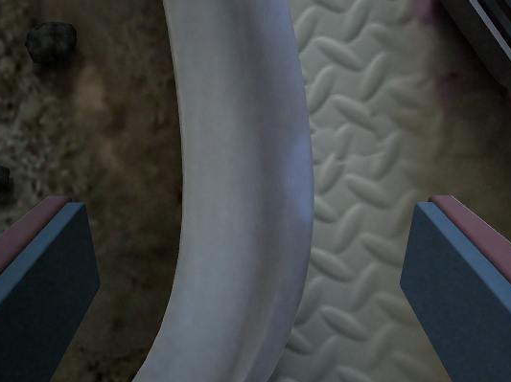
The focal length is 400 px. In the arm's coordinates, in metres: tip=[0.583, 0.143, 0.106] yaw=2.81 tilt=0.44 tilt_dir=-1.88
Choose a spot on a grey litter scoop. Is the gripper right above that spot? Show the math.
Grey litter scoop: pixel (467, 15)
Spot straight below the gripper: (250, 226)
Error right in the image ≈ 0.110 m
Error up in the image ≈ 0.099 m
Image right, in the arm's axes = (cos(yaw), sin(yaw)) = (cos(2.81), sin(2.81)) = (-0.946, 0.326)
Image up, in the arm's axes = (-sin(yaw), cos(yaw)) = (-0.326, -0.946)
Move = error right × image right + error up × image up = 0.110 × (-0.946, 0.326) + 0.099 × (-0.326, -0.946) = (-0.136, -0.058) m
Target = tip + move = (0.583, 0.143) + (-0.136, -0.058) = (0.447, 0.085) m
Distance to move = √((-0.136)² + (-0.058)²) = 0.148 m
Lined up (within 0.02 m)? 0.148 ≥ 0.02, so no
